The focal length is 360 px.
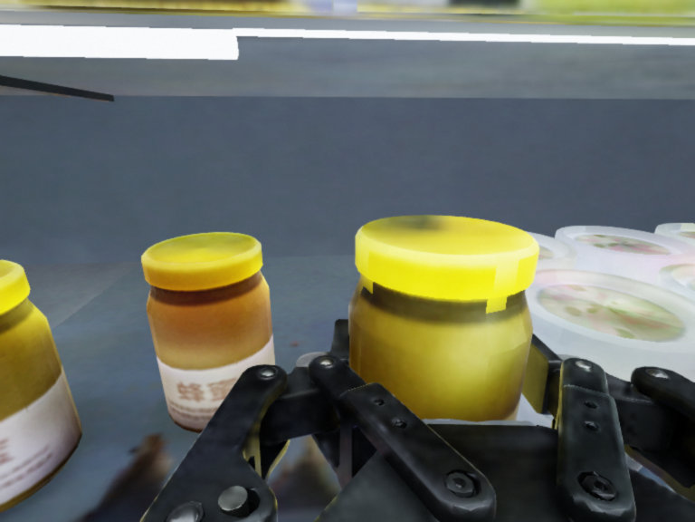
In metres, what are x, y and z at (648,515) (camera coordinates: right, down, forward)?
(0.056, 0.047, 0.066)

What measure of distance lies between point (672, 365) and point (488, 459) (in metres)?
0.122

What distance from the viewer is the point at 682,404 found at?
96 millimetres

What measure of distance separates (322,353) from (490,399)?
0.193 feet

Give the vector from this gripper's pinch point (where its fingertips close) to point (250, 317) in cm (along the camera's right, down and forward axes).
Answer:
(-8.9, -0.2, 3.1)

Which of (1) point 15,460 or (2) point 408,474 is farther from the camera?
(1) point 15,460

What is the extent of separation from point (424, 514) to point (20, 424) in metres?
0.196

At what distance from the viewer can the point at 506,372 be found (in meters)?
0.114

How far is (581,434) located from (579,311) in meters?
0.128

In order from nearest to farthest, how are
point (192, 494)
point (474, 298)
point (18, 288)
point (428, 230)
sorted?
point (192, 494) < point (474, 298) < point (428, 230) < point (18, 288)

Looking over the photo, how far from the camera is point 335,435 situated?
0.376 feet

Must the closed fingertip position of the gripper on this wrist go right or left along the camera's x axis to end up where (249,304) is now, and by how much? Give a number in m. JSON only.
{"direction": "left", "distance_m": 0.090}

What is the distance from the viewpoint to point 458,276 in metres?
0.103

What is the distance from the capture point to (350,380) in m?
0.105

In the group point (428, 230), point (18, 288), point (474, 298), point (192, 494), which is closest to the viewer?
point (192, 494)

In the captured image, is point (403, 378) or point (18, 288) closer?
point (403, 378)

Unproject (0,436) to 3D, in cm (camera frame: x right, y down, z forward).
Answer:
(-15.5, 7.8, 15.9)

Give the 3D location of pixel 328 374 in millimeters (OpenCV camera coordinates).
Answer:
(-6, 34, 108)

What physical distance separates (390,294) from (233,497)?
69 mm

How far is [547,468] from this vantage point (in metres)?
0.077

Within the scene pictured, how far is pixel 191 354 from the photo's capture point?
0.620 feet

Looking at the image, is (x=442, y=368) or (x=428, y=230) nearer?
(x=442, y=368)

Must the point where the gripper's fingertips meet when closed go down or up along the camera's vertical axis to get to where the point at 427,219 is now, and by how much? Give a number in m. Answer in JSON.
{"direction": "up", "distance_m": 0.051}

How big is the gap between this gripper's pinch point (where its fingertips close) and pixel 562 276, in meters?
0.119

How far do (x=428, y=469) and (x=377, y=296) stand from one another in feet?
0.196

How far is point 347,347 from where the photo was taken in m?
0.131

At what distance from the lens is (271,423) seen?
0.354 feet
